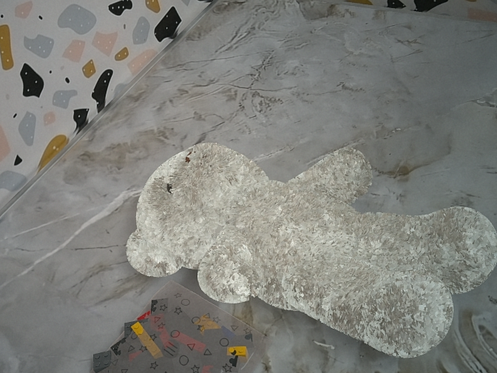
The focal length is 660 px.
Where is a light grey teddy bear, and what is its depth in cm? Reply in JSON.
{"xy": [407, 304], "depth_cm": 47.2}
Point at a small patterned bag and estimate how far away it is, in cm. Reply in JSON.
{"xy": [191, 359], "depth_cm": 55.3}
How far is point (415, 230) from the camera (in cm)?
55.1
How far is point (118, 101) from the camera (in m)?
0.871
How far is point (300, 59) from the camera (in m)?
0.843
